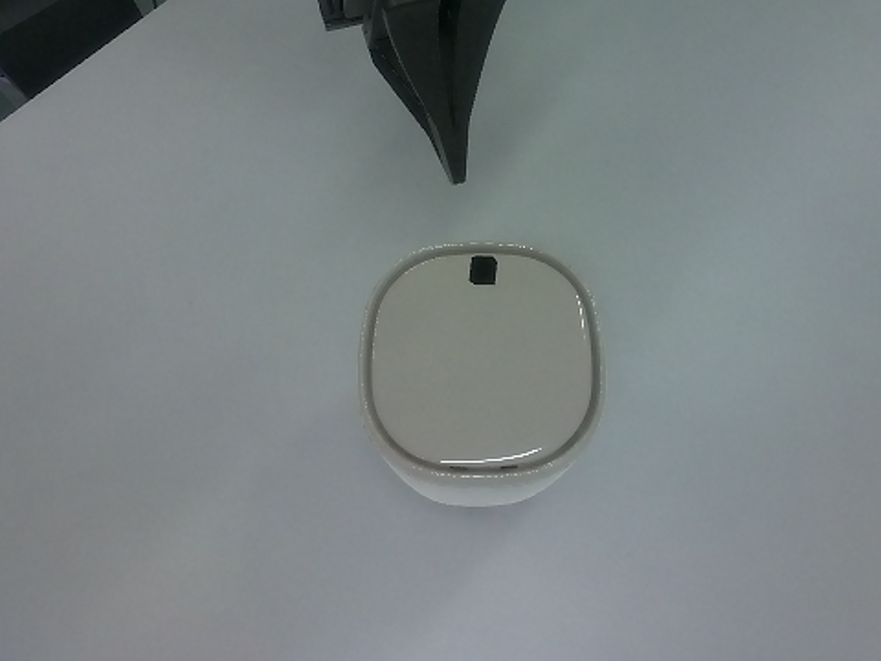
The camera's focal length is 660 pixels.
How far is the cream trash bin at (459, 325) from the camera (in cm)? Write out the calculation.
Real span ≈ 14.7 cm
Edge pixels: (481, 242), (481, 506)
Apparent span = 506 - 242 = 264 px
Distance = focal length × real span / apparent span = 660 × 14.7 / 264 = 36.8 cm
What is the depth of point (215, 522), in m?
0.434
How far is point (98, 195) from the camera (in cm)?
53.5
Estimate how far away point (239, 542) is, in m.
0.430
